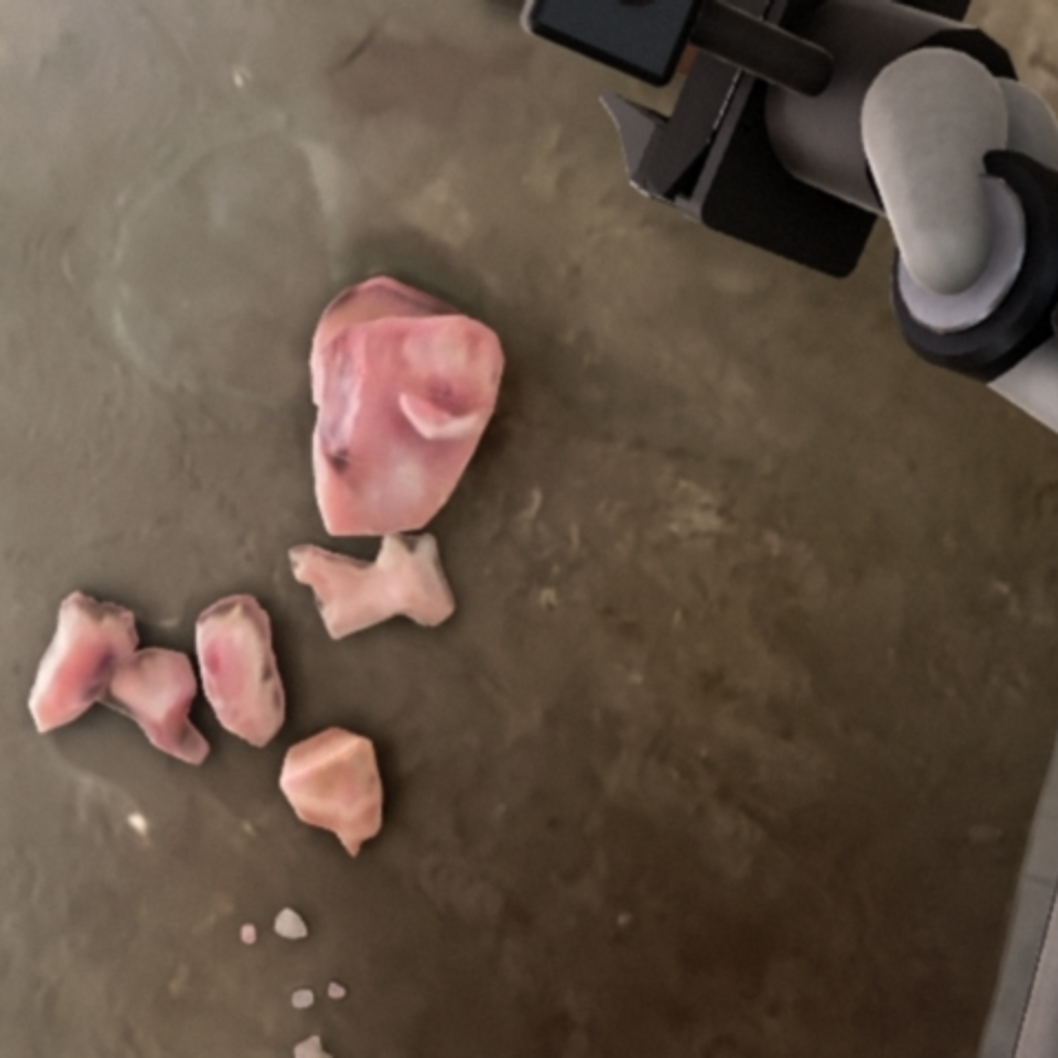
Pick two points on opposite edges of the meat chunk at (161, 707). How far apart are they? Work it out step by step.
Physical size ~ 3.2 cm
Endpoints: (143, 731), (191, 670)
Apparent size = sqrt((191 - 143)**2 + (731 - 670)**2) = 78 px
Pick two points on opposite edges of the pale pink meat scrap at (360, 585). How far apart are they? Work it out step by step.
Physical size ~ 5.2 cm
Endpoints: (315, 592), (442, 574)
Apparent size = sqrt((442 - 315)**2 + (592 - 574)**2) = 128 px
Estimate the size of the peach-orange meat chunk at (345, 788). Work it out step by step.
Physical size ~ 4.5 cm
Endpoints: (297, 745), (381, 821)
Apparent size = sqrt((381 - 297)**2 + (821 - 745)**2) = 113 px
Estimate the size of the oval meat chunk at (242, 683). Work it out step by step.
Physical size ~ 6.0 cm
Endpoints: (224, 597), (255, 744)
Apparent size = sqrt((255 - 224)**2 + (744 - 597)**2) = 150 px
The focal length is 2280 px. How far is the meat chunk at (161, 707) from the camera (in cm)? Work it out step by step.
Depth = focal length * physical size / apparent size = 2280 * 3.2 / 78 = 93.5 cm
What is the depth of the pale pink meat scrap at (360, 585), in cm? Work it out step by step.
Depth = focal length * physical size / apparent size = 2280 * 5.2 / 128 = 92.6 cm
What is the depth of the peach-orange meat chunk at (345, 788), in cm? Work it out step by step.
Depth = focal length * physical size / apparent size = 2280 * 4.5 / 113 = 90.8 cm
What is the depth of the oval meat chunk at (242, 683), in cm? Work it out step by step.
Depth = focal length * physical size / apparent size = 2280 * 6.0 / 150 = 91.2 cm
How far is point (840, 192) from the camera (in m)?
0.643
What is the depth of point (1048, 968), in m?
1.615
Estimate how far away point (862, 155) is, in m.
0.618
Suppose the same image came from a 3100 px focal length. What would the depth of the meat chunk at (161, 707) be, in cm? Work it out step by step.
Depth = focal length * physical size / apparent size = 3100 * 3.2 / 78 = 127.2 cm
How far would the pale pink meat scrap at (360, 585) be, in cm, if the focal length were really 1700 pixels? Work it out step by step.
Depth = focal length * physical size / apparent size = 1700 * 5.2 / 128 = 69.1 cm
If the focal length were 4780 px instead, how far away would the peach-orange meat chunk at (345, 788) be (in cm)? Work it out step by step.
Depth = focal length * physical size / apparent size = 4780 * 4.5 / 113 = 190.4 cm
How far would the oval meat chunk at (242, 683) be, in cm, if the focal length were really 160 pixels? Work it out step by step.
Depth = focal length * physical size / apparent size = 160 * 6.0 / 150 = 6.4 cm
